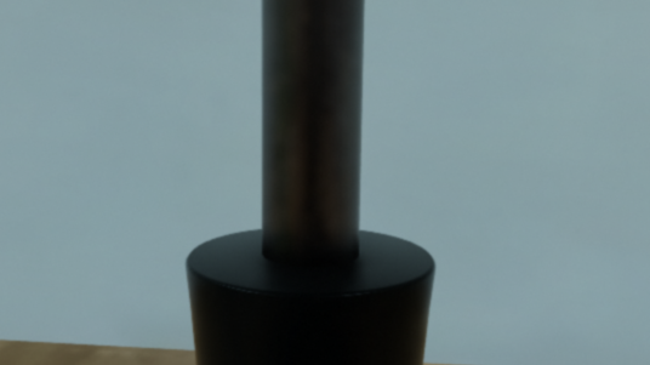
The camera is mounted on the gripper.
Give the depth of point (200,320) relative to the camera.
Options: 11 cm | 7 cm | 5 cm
7 cm
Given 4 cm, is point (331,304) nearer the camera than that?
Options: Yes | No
No
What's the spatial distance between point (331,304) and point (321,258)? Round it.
1 cm.
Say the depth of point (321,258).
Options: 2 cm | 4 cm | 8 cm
8 cm
